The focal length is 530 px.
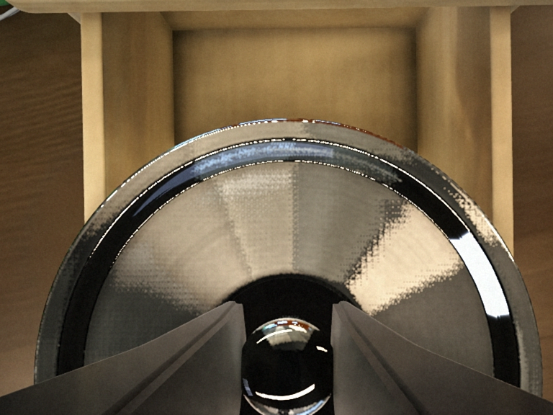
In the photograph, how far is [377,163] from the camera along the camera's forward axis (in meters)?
0.108

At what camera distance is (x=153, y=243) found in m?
0.109

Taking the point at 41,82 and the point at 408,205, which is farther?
the point at 41,82

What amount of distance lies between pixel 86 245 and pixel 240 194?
3.2cm

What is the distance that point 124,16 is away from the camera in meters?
0.159

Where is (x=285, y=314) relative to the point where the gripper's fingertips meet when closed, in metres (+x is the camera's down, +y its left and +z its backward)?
(0.000, 0.000, -0.005)

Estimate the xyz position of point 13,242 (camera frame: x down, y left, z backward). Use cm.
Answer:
(1.5, 11.6, -23.9)

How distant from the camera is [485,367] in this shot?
0.102 m

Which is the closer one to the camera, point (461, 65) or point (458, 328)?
point (458, 328)

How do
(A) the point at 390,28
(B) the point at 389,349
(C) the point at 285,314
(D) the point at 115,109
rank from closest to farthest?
1. (B) the point at 389,349
2. (C) the point at 285,314
3. (D) the point at 115,109
4. (A) the point at 390,28

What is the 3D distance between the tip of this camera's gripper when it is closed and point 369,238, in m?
0.024

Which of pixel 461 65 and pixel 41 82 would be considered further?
pixel 41 82

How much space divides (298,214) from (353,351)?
0.155 feet

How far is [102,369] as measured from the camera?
0.049 m

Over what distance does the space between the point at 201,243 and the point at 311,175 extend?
2.6 cm

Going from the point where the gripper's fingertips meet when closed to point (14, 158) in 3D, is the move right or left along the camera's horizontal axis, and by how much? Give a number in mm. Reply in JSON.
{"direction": "left", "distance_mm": 117}

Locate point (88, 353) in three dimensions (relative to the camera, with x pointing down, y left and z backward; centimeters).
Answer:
(2.9, 3.7, -10.6)

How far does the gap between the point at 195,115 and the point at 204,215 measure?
122mm

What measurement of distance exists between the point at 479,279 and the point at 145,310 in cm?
6.7

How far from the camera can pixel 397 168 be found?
107 mm

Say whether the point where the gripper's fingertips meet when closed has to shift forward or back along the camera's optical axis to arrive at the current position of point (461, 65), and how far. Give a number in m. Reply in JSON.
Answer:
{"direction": "forward", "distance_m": 0.064}

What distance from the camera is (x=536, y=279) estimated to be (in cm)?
23.3

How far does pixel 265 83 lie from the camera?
0.222m

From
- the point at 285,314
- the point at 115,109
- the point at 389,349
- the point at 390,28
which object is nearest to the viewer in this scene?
the point at 389,349

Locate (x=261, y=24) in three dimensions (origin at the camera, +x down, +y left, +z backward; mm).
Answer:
(-74, 6, -216)

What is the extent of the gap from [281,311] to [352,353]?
4.0 centimetres

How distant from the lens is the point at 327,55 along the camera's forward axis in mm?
221
